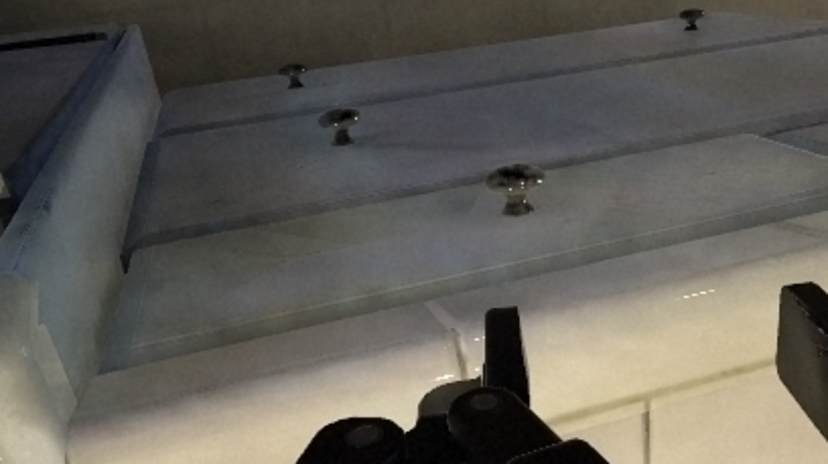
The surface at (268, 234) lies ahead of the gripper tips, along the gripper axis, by 23.8 cm.
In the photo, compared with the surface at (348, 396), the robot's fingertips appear higher.
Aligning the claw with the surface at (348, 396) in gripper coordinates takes 8.0 cm to the left and 5.4 cm down.
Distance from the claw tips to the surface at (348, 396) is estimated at 11.9 cm.
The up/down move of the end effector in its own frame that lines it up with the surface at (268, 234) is 5.3 cm down.
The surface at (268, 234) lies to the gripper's left.
